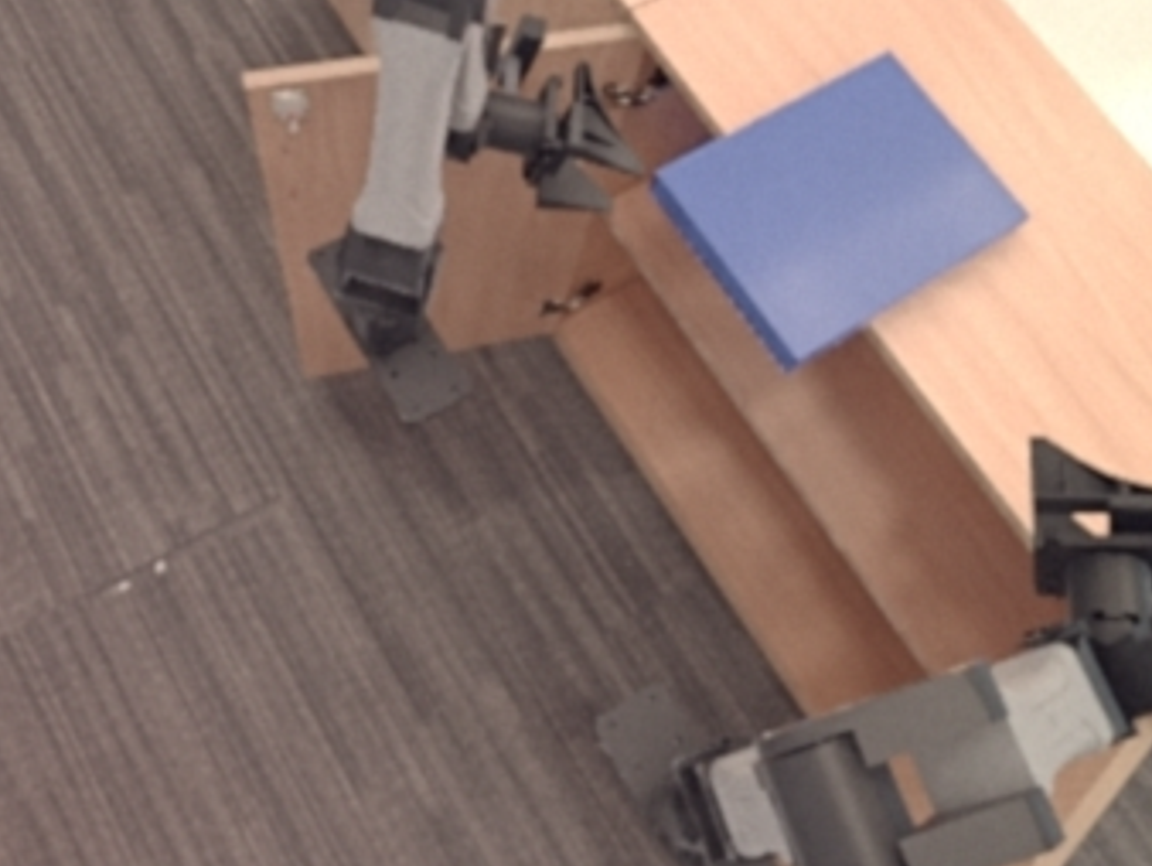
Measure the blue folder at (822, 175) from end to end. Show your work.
Actual span ~ 24.2 cm
Edge pixels: (778, 105), (901, 302)
Span in pixels = sqrt((901 - 778)**2 + (302 - 105)**2) = 232 px
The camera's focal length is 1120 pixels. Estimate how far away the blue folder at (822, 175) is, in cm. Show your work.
Depth = focal length * actual span / span in pixels = 1120 * 24.2 / 232 = 116.8 cm
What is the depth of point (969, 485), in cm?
152.0
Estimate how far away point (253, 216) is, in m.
2.06
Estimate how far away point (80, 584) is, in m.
1.78
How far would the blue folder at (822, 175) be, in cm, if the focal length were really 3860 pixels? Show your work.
Depth = focal length * actual span / span in pixels = 3860 * 24.2 / 232 = 402.6 cm
